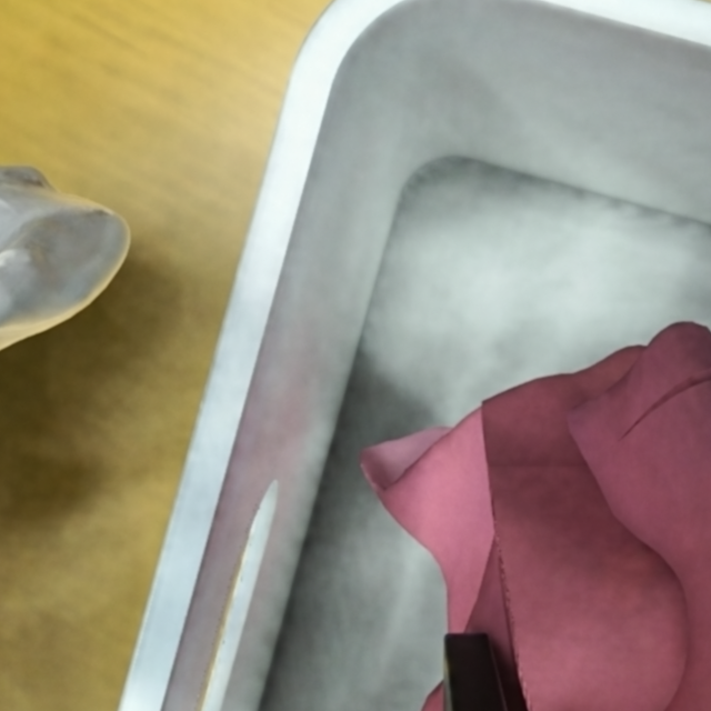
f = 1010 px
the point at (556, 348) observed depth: 300 millimetres
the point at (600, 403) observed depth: 145 millimetres
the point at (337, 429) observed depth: 306 millimetres
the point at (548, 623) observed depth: 121 millimetres
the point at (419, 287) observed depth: 302 millimetres
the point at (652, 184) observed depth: 252 millimetres
